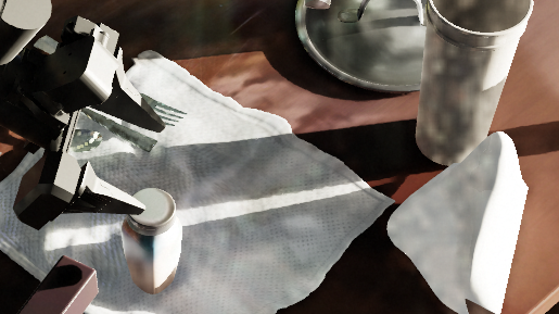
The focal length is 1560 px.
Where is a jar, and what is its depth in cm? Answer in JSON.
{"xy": [150, 262], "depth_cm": 134.2}
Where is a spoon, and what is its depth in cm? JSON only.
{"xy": [123, 132], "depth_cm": 150.3}
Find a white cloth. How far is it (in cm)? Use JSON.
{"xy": [478, 248], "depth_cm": 139.1}
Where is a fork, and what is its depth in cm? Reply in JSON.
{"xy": [148, 100], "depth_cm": 153.0}
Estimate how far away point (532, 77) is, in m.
1.583
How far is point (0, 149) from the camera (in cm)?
148.8
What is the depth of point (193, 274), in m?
1.405
